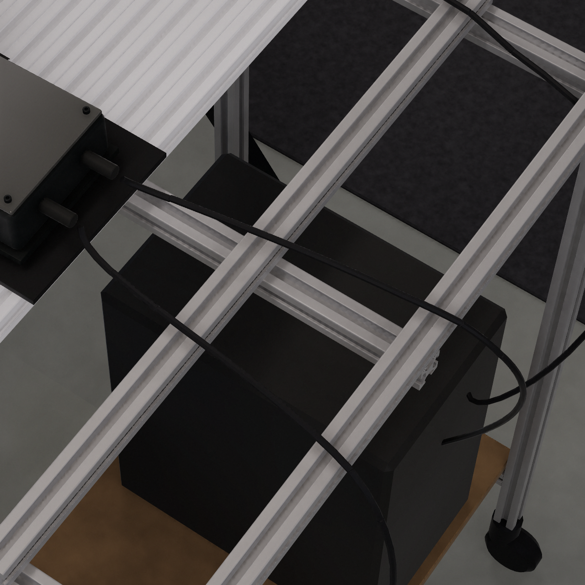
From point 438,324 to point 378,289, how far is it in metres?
0.298

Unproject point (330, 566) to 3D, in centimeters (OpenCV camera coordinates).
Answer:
(2.9, 21.0, 153.4)

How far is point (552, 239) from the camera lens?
202.4cm

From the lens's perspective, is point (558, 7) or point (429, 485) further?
point (558, 7)

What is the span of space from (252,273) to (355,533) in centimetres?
36.8

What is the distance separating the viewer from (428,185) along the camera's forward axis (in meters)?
2.057

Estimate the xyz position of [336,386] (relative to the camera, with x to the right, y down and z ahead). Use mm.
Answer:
(31, 65, 1389)

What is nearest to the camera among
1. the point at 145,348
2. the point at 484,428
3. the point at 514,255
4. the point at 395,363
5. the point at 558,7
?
the point at 395,363

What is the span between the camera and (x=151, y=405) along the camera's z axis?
111.9cm

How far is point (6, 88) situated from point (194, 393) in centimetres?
36.5

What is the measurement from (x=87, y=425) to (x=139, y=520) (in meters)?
0.578

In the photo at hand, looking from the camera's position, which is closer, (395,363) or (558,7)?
(395,363)

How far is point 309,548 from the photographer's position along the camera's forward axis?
5.030 ft

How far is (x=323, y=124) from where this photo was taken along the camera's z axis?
6.876 ft

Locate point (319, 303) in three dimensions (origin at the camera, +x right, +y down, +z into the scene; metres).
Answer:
(0.016, 0.006, 1.166)

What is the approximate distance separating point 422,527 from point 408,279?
22.7 cm

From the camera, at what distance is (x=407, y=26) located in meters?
2.170

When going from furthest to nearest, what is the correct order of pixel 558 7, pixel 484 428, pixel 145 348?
1. pixel 558 7
2. pixel 145 348
3. pixel 484 428

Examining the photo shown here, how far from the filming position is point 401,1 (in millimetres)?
1312

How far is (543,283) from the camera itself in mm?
1996

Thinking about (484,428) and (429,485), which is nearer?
(484,428)

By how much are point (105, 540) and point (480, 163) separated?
0.644 metres

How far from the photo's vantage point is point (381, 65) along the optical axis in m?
2.140
